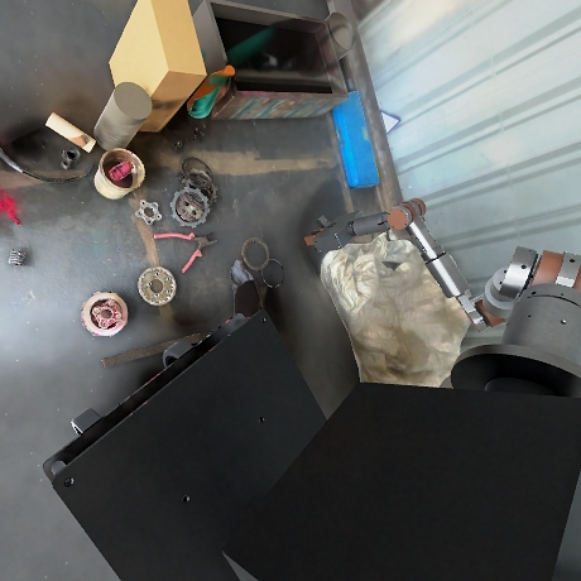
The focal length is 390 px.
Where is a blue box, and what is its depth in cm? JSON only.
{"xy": [347, 118], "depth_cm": 161.5}
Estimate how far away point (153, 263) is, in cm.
109.5
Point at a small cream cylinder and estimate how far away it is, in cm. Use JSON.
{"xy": [66, 128], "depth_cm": 98.3}
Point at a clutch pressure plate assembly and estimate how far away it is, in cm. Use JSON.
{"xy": [104, 306], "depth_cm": 95.5}
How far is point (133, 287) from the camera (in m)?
1.052
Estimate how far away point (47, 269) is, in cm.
94.1
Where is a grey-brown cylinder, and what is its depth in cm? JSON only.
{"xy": [126, 100], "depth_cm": 91.9}
